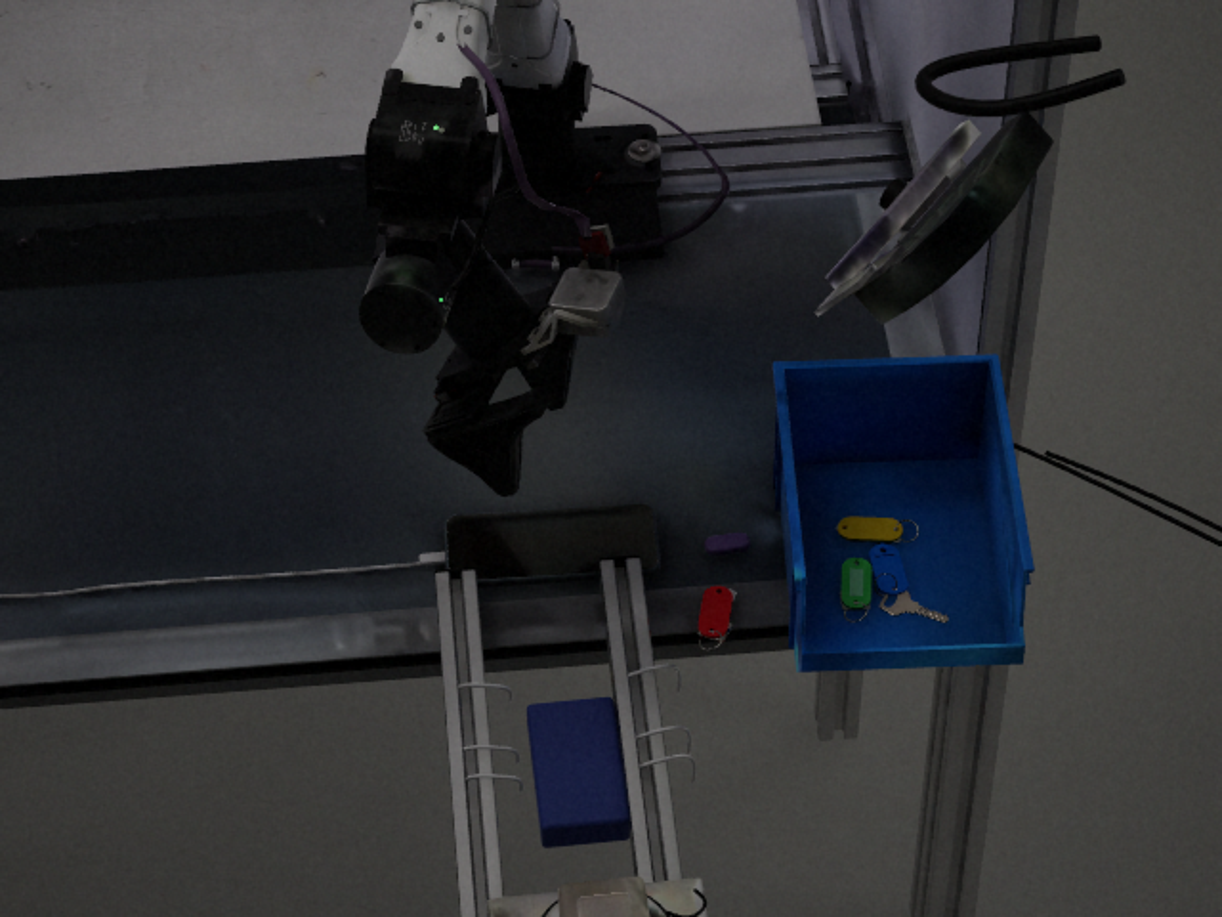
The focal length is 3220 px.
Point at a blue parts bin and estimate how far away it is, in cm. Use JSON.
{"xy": [944, 446], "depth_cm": 243.4}
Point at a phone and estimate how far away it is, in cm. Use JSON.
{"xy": [627, 532], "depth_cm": 239.2}
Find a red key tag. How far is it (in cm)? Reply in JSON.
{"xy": [713, 608], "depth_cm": 234.7}
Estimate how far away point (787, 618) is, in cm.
234.7
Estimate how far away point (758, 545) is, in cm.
239.5
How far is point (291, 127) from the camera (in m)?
2.715
